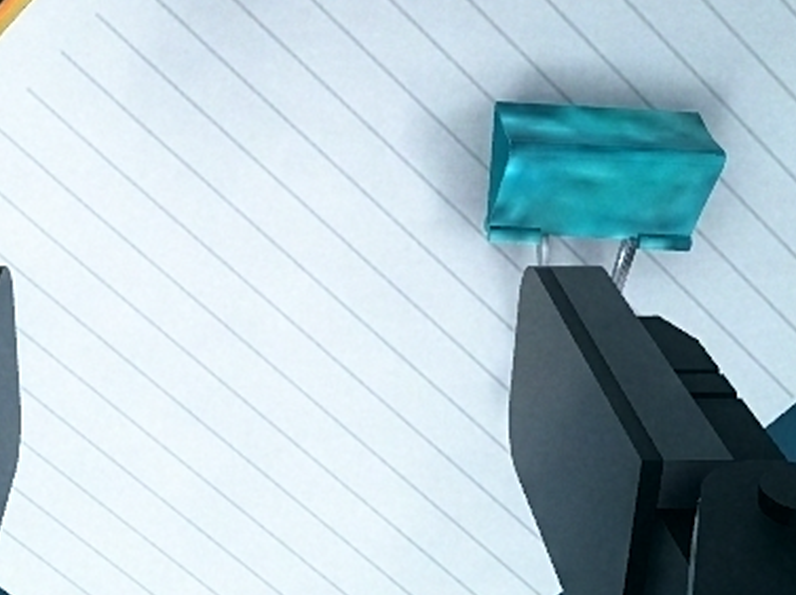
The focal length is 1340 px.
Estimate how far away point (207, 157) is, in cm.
21.0
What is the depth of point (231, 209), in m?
0.213
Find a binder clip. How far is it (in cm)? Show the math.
Position in the image: (581, 195)
Edge pixels: (488, 191), (705, 205)
Span in pixels = √((705 - 488)² + (205 - 191)²) = 217 px
Real span ≈ 3.2 cm
Distance from the camera = focal length · real span / span in pixels = 1340 · 3.2 / 217 = 19.8 cm
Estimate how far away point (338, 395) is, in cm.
22.6
